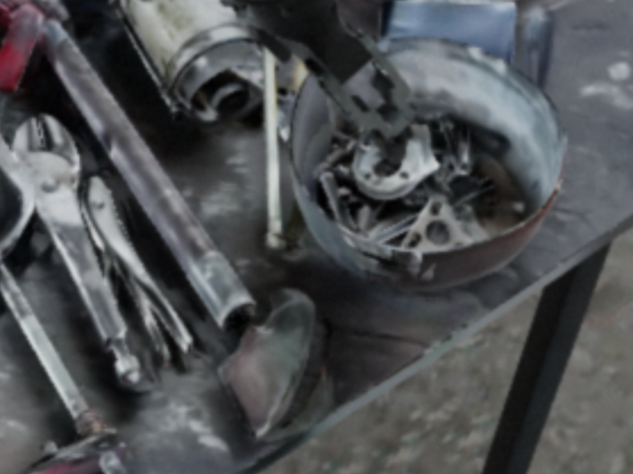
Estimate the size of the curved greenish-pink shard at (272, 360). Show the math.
Actual span ~ 8.5 cm
Endpoints: (238, 411), (312, 302)
Span in pixels = sqrt((312 - 238)**2 + (411 - 302)**2) = 132 px
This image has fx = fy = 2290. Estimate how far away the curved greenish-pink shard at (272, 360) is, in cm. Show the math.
Depth = focal length * actual span / span in pixels = 2290 * 8.5 / 132 = 147.5 cm
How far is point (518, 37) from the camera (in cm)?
167.4
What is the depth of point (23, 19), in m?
1.558
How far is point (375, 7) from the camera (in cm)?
167.4
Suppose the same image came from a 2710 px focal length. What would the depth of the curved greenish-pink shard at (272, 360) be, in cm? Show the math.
Depth = focal length * actual span / span in pixels = 2710 * 8.5 / 132 = 174.5 cm
